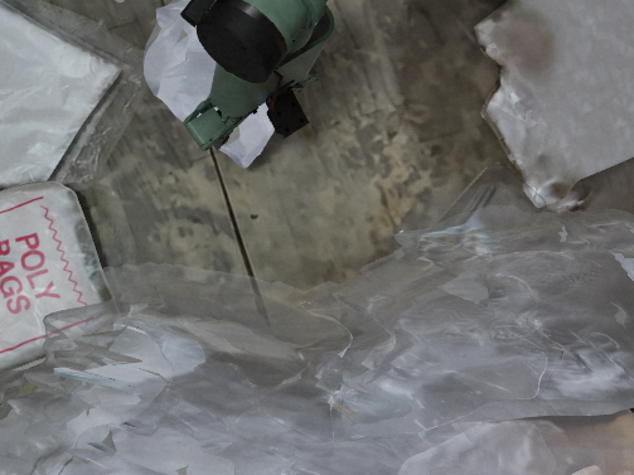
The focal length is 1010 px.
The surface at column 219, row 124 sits 93 cm from the camera.
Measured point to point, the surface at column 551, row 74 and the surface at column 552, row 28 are 5 cm apart.
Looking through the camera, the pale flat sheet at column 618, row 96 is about 108 cm away.
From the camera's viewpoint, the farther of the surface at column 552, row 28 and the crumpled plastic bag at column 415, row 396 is the surface at column 552, row 28.
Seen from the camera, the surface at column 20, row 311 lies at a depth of 98 cm.
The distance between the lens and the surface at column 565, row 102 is 108 cm.
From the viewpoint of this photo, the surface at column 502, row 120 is 108 cm away.
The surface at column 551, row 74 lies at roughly 108 cm from the camera.
